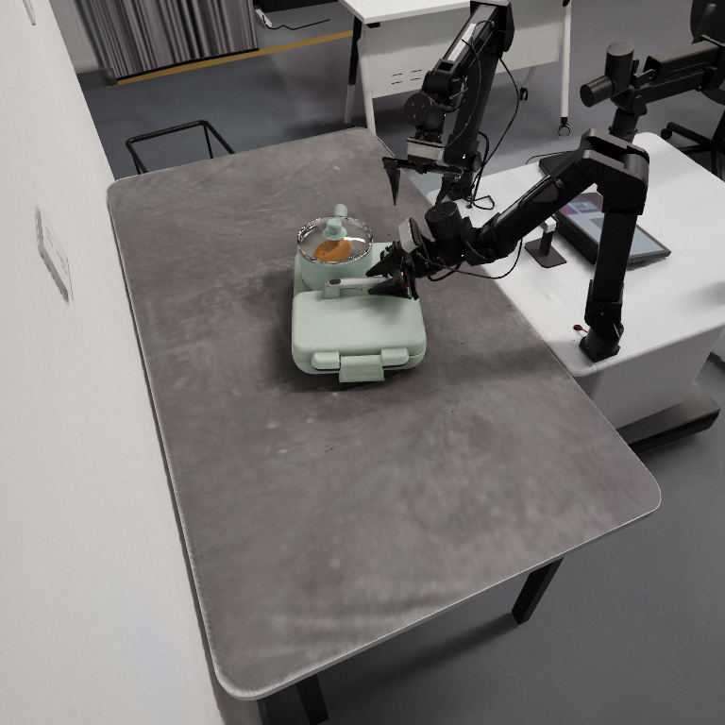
**Tell me if the clear lid at (x=316, y=241) is nearer to the camera than 0.51m. True or false?**
false

**Relative to the camera, is point (x=11, y=389) farther off than point (x=662, y=167)? True or false?**
false

**Does point (x=458, y=67) sit beyond the 0.6m mark from the camera? True or false?**
true

**What's the straight distance from point (x=499, y=30) over to the clear lid at (x=316, y=241) in m? Roughly is fine.**
0.6

**Compute the norm of the vector from point (x=458, y=67) to point (x=577, y=361). I need it in m. Roughly is fine.**
0.6

**what's the real distance point (x=500, y=231) to point (x=662, y=167)
I need it in m. Roughly is fine.**
0.8

**In the actual world, point (x=11, y=389) is how far from point (x=558, y=372) in m? Roughly is fine.**
1.0

